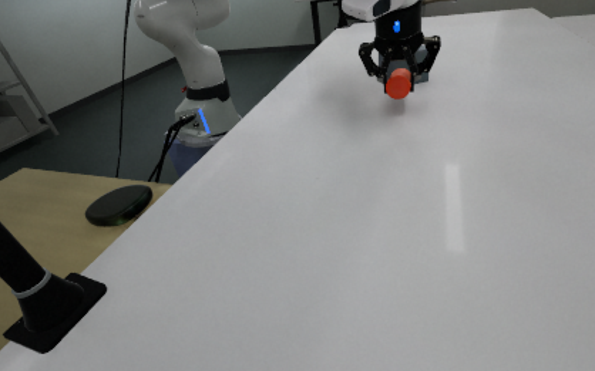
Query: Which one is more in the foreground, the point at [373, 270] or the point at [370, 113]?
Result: The point at [373, 270].
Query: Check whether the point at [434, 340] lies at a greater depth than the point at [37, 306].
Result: No.
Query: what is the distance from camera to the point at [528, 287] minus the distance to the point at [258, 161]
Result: -0.249 m.
